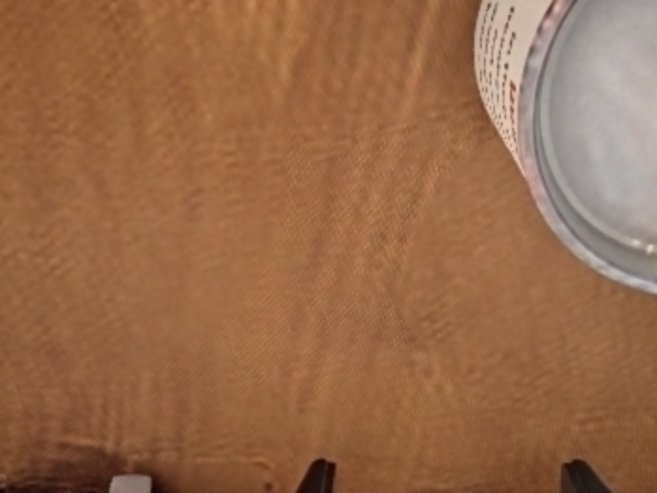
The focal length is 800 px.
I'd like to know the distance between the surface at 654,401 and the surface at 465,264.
About 2.6 in.

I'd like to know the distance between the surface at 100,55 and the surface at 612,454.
About 6.6 in.

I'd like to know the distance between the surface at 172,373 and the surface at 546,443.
About 4.0 in.

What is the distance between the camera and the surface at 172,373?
About 8.3 in.

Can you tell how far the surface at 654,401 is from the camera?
About 8.3 in.

